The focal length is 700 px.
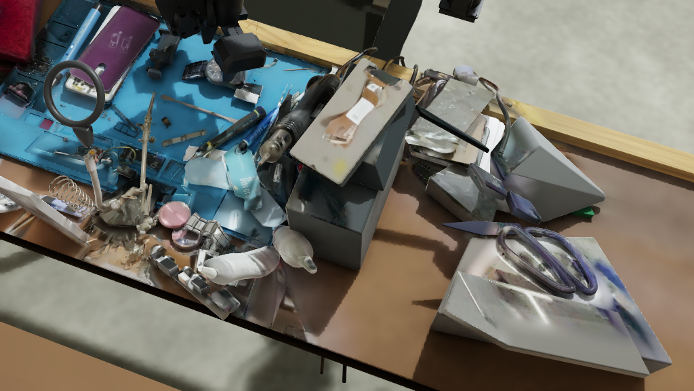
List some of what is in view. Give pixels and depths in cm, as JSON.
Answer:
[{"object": "teal card", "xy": [239, 173], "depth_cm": 98.4}, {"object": "pink faced watch", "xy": [178, 213], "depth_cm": 93.7}, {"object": "pale blue plastic sheet", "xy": [207, 171], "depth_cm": 99.2}]

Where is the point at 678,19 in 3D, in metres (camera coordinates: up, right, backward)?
(0.543, 1.022, -2.162)

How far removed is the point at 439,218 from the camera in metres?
0.97

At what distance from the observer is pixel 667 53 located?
209.6cm

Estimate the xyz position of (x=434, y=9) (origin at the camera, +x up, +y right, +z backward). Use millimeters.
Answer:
(570, 267, -2144)

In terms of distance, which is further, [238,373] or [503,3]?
[503,3]

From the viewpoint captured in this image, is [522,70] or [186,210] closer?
[186,210]

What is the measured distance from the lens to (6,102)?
3.393ft

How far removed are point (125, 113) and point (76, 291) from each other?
802 mm

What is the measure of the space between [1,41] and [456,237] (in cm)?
72.3

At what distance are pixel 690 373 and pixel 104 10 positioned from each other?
3.253 feet

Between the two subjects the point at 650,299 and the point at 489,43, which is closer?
the point at 650,299

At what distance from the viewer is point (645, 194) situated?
0.99 metres

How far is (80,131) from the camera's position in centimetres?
80.7

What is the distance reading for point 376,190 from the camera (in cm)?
84.1

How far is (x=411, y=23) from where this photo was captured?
1296 millimetres

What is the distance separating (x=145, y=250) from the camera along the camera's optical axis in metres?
0.92

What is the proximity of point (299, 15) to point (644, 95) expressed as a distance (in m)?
1.08
